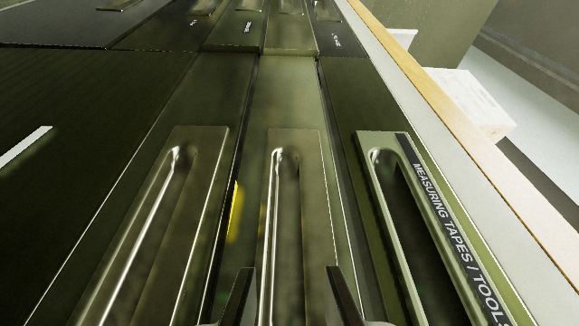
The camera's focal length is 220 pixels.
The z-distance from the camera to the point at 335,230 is 5.9 inches.
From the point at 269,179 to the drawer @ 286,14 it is 16.9 inches.
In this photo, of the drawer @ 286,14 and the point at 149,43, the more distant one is the drawer @ 286,14.
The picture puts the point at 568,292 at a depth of 5.1 inches.
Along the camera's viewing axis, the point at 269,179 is 6.7 inches out.
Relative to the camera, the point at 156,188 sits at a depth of 6.6 inches.
